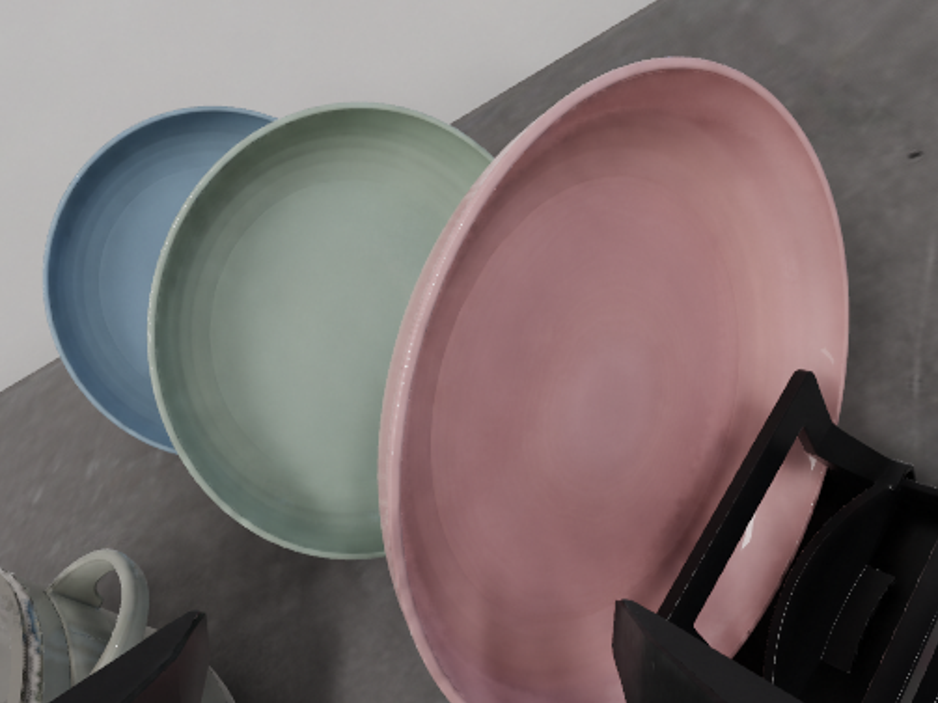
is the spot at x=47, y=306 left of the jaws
yes
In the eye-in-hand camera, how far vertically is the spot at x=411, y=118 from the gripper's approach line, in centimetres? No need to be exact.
up by 10
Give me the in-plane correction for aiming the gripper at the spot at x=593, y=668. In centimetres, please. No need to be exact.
right by 6, down by 8
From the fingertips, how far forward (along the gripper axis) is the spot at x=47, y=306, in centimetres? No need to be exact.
28
